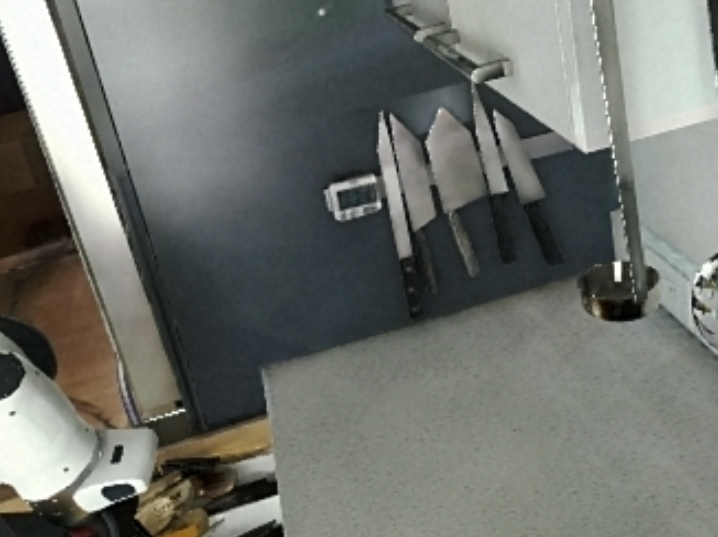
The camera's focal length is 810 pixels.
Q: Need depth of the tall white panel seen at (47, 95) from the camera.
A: 1120 mm
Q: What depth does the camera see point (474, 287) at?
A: 1364 mm
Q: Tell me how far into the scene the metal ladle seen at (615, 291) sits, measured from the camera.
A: 601 mm
